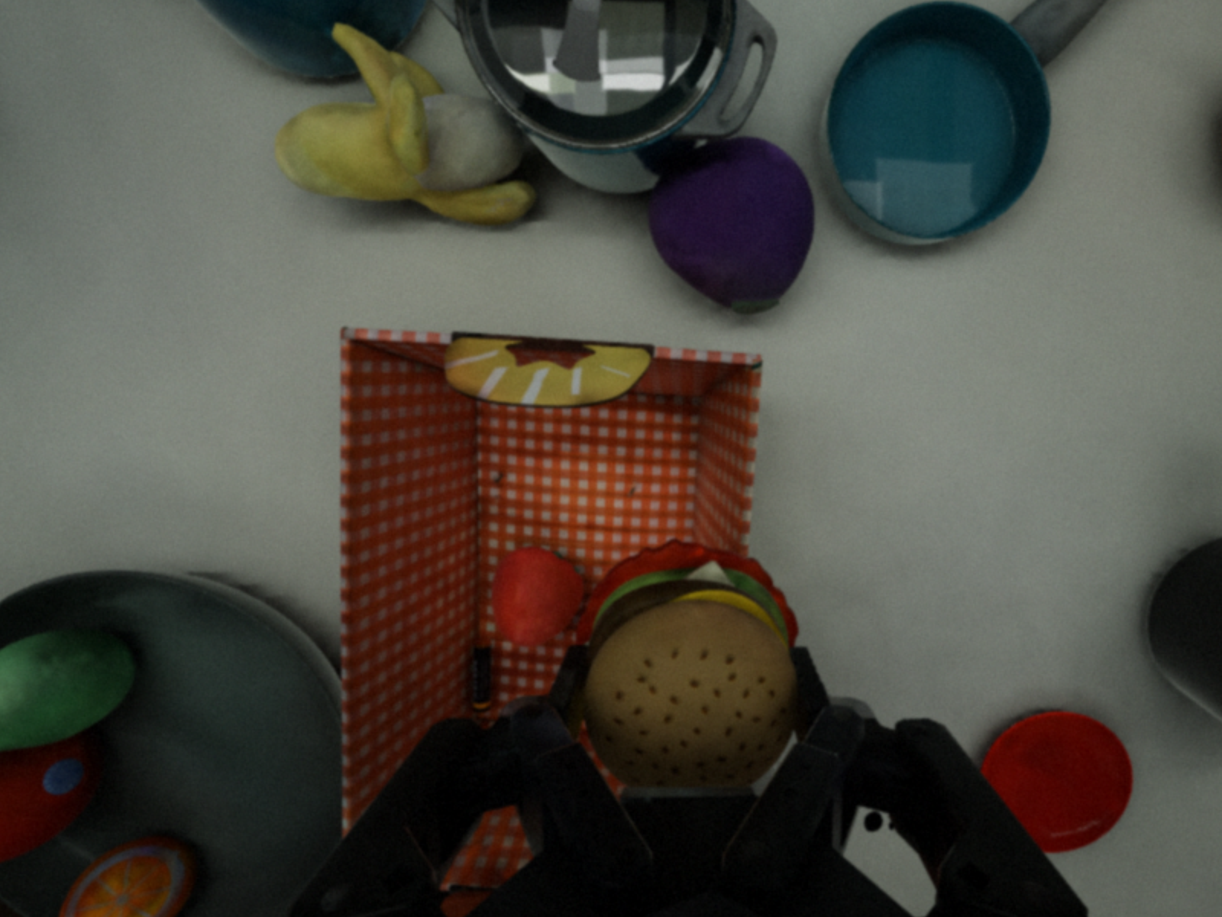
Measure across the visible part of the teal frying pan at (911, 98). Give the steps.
Actual size ≈ 9.5 cm
Opposite edges: (887, 17), (1050, 110)
Size in pixels = √((1050 - 887)² + (110 - 17)²) = 188 px
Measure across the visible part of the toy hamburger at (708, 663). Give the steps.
Actual size ≈ 6.6 cm
Opposite edges: (585, 661), (794, 665)
Size in pixels = √((794 - 585)² + (665 - 661)²) = 209 px
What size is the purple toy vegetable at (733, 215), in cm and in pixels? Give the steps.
Actual size ≈ 8.2 cm
Opposite edges: (667, 168), (803, 265)
Size in pixels = √((803 - 667)² + (265 - 168)²) = 167 px
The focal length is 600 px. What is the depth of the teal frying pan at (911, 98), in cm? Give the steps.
Depth = focal length · actual size / size in pixels = 600 · 9.5 / 188 = 30.3 cm
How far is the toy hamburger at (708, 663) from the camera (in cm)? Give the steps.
Depth = focal length · actual size / size in pixels = 600 · 6.6 / 209 = 18.9 cm
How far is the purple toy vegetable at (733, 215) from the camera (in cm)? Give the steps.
Depth = focal length · actual size / size in pixels = 600 · 8.2 / 167 = 29.5 cm
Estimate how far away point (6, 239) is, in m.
0.340
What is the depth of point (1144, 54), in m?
0.323
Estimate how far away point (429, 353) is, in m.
0.268
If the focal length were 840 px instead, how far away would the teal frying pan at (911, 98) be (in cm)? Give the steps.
Depth = focal length · actual size / size in pixels = 840 · 9.5 / 188 = 42.4 cm
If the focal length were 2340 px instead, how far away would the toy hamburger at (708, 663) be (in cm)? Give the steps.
Depth = focal length · actual size / size in pixels = 2340 · 6.6 / 209 = 73.9 cm
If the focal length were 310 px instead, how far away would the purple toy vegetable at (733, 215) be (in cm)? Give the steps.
Depth = focal length · actual size / size in pixels = 310 · 8.2 / 167 = 15.2 cm
